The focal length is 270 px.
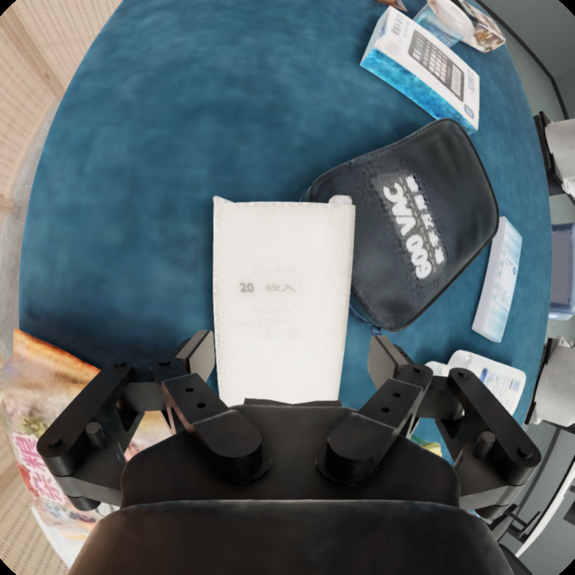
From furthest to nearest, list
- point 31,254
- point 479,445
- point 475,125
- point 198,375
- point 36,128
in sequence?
1. point 36,128
2. point 475,125
3. point 31,254
4. point 198,375
5. point 479,445

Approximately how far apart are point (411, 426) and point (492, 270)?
0.870 feet

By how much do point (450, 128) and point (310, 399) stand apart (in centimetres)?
25.6

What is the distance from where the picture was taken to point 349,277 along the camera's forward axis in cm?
14.4

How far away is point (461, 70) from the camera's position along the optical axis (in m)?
0.211

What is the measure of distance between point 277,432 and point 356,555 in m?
0.054

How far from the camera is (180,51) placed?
162 millimetres

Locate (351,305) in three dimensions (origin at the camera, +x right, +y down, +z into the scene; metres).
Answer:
(0.047, 0.013, 0.196)

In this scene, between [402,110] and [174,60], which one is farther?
[402,110]

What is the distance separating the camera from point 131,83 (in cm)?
15.5

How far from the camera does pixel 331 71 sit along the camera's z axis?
0.199 meters

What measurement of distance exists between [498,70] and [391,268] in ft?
1.749

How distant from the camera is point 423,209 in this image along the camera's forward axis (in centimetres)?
17.6

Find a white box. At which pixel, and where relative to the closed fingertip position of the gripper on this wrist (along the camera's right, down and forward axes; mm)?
(255,282), offset (-19, -35, -2)

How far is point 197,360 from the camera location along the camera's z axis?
114mm

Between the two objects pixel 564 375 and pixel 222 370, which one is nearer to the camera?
pixel 222 370

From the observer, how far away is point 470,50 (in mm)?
262

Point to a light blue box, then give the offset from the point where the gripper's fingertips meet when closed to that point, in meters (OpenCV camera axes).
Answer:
(498,287), offset (0.239, -0.033, 0.098)

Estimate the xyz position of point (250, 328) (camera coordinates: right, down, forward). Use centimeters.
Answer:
(-2.1, 2.3, 15.2)
